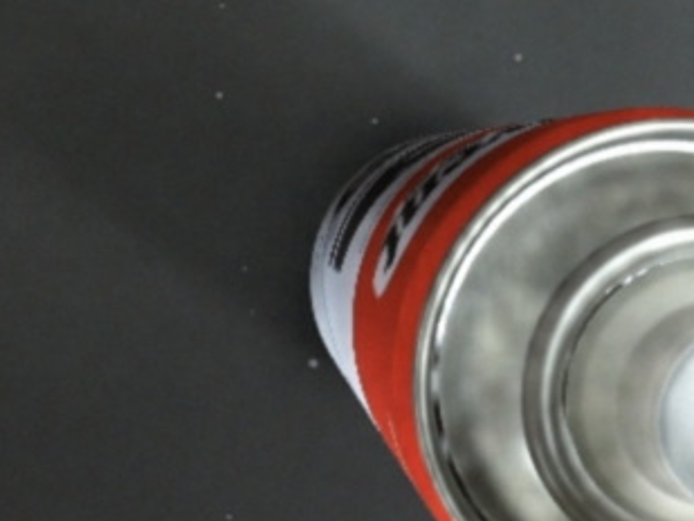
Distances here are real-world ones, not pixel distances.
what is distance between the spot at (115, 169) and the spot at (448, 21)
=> 0.066 metres
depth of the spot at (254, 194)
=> 0.295 metres
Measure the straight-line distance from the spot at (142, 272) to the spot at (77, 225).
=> 0.015 metres
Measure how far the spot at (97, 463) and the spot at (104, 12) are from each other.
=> 0.085 metres
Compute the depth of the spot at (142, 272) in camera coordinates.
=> 0.299 metres
